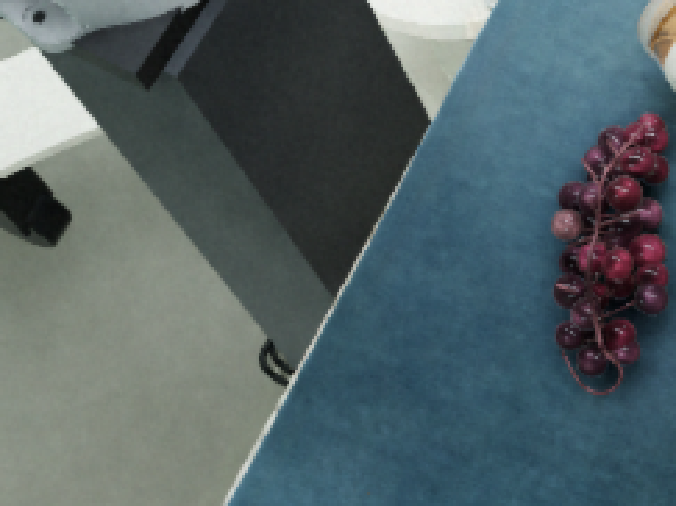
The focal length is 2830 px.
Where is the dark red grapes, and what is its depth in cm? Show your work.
Position in the image: (618, 243)
Edges: (561, 254), (666, 254)
Size in pixels = 666 − 561 = 105 px
Actual size ≈ 5.7 cm
Depth = focal length × actual size ÷ size in pixels = 2830 × 5.7 ÷ 105 = 153.6 cm
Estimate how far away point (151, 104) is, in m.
1.718
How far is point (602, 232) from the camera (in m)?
1.510
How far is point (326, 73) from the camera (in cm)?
179.9
